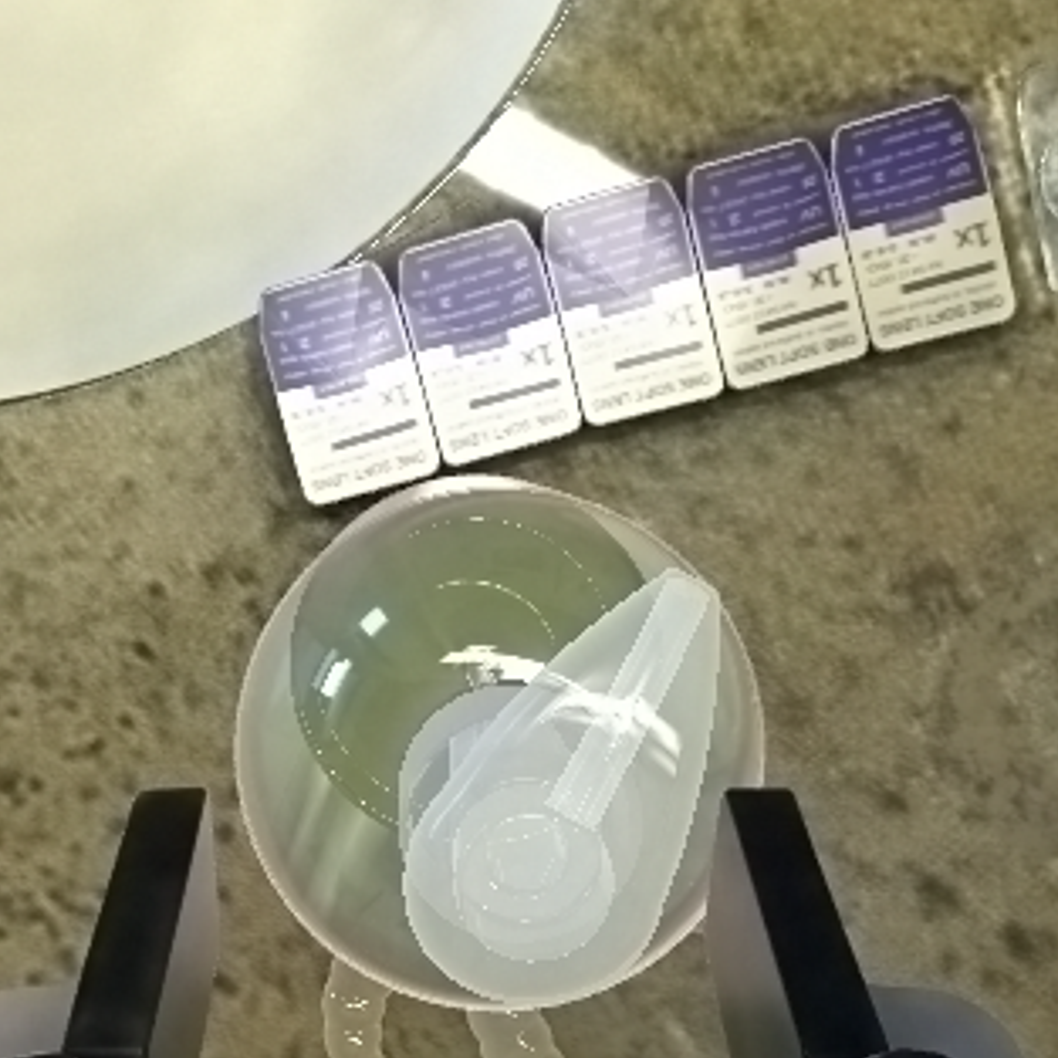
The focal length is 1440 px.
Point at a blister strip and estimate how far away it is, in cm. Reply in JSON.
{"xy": [637, 268], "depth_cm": 28.6}
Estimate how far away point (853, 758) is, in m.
0.307
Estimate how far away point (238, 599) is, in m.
0.303
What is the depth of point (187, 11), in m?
0.415
